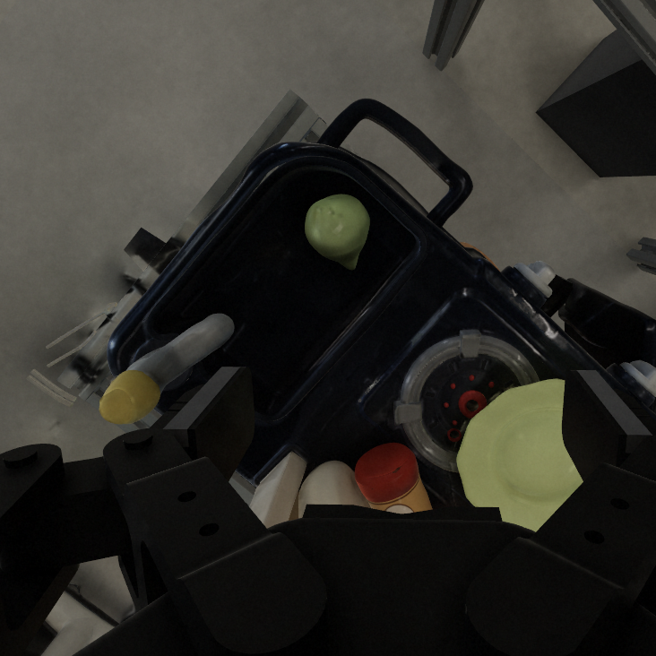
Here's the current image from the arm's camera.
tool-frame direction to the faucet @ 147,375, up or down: down
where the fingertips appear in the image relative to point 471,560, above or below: above
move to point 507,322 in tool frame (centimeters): 5.4 right, then 2.3 down, then 14.2 forward
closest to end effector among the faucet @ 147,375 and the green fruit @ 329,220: green fruit
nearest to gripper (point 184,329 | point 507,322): point 507,322
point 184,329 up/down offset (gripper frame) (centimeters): 2.7 down
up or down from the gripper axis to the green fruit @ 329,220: up
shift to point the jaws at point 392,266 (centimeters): 1.1 left, then 0.4 up
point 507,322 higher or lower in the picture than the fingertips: higher
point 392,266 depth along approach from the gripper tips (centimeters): 16.5
